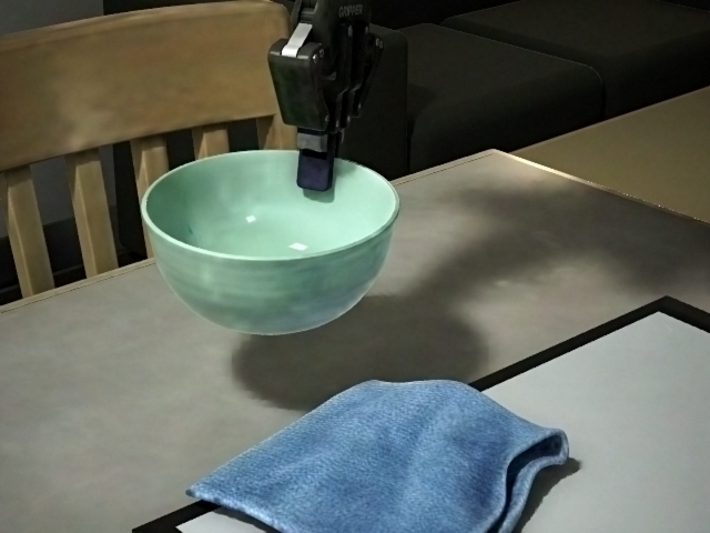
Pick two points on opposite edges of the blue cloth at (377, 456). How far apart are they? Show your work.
True span ≈ 17.7 cm
Edge pixels: (238, 456), (569, 456)
Span in pixels = 569 - 238 = 331 px
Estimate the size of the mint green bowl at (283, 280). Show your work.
True span ≈ 13.5 cm
Edge pixels: (150, 242), (390, 242)
Span in pixels = 390 - 150 = 240 px
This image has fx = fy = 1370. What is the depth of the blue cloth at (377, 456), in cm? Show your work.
Distance = focal length * true span / span in pixels = 1370 * 17.7 / 331 = 73.3 cm
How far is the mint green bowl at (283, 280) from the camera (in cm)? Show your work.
Distance = focal length * true span / span in pixels = 1370 * 13.5 / 240 = 77.1 cm
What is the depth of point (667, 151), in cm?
224.1
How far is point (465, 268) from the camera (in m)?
1.025
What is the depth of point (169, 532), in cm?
69.2
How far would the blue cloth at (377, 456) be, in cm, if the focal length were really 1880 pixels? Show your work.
Distance = focal length * true span / span in pixels = 1880 * 17.7 / 331 = 100.5 cm
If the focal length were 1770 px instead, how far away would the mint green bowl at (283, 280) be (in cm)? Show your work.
Distance = focal length * true span / span in pixels = 1770 * 13.5 / 240 = 99.6 cm
